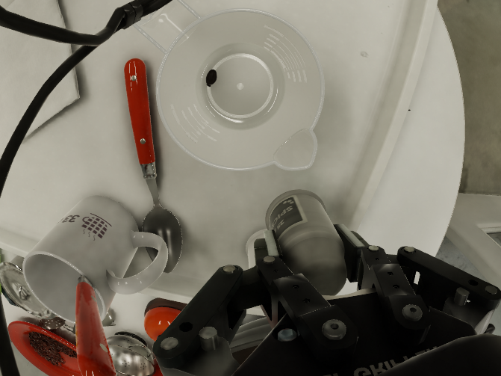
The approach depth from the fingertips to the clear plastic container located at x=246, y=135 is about 4 cm.
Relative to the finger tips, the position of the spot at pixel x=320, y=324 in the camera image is lower.
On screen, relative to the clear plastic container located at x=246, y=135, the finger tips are lower.
